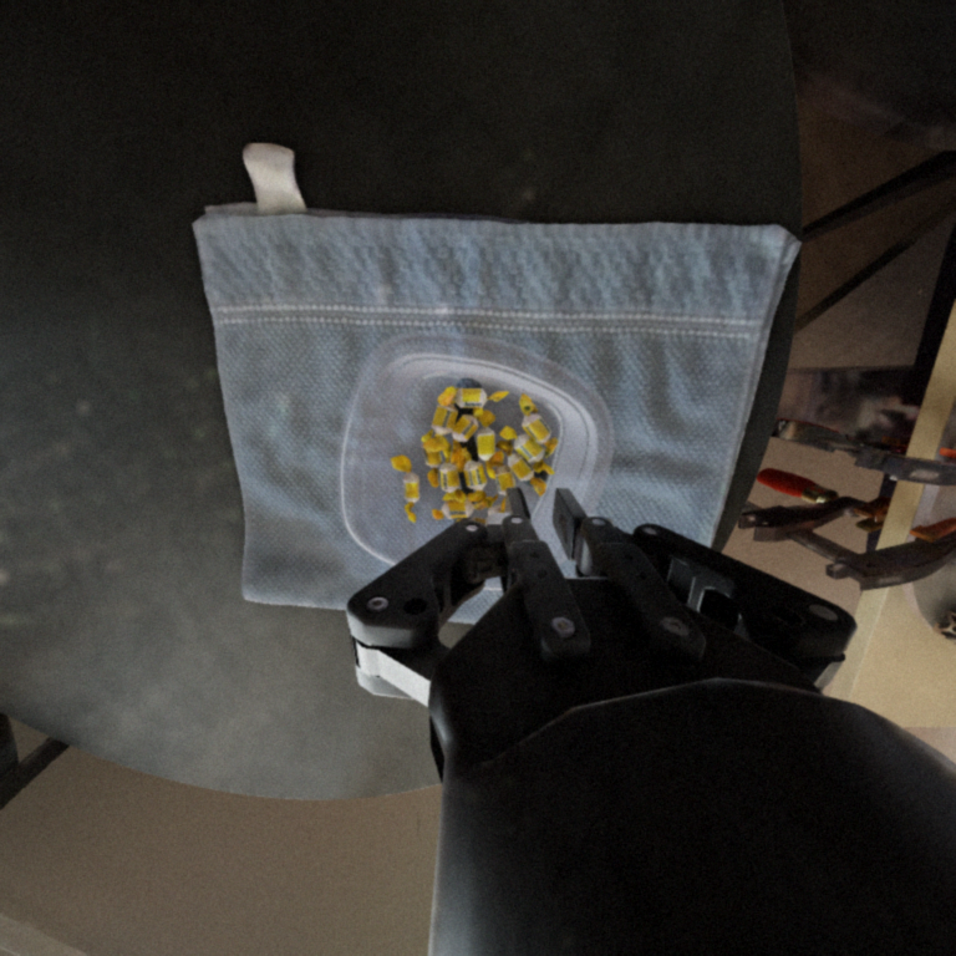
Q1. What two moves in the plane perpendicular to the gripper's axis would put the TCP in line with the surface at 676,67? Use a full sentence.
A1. The in-plane displacement from the gripper axis to the surface at 676,67 amounts to 8.8 centimetres right and 23.8 centimetres up.

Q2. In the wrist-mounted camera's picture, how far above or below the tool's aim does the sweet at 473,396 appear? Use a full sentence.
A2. In the wrist view, the vertical jog that puts the tool tip in line with the sweet at 473,396 is 4.8 centimetres up.

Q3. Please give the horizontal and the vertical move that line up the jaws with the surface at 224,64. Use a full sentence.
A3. The planar move that aligns the end effector with the surface at 224,64 is 19.4 centimetres left and 25.3 centimetres up.

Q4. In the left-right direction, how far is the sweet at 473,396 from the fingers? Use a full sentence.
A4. Measured sideways from the fingers, the position of the sweet at 473,396 is 3.4 centimetres left.

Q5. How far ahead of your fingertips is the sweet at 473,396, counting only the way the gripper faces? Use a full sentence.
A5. Counting only the direction the gripper points, the sweet at 473,396 is ahead of the jaw tips by 8.4 centimetres.

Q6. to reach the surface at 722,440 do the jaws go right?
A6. yes

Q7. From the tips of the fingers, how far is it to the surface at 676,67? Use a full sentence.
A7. The surface at 676,67 lies roughly 27.5 centimetres from the fingertips.

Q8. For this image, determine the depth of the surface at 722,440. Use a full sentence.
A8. Seen from the camera, the surface at 722,440 lies at a depth of 24.9 centimetres.

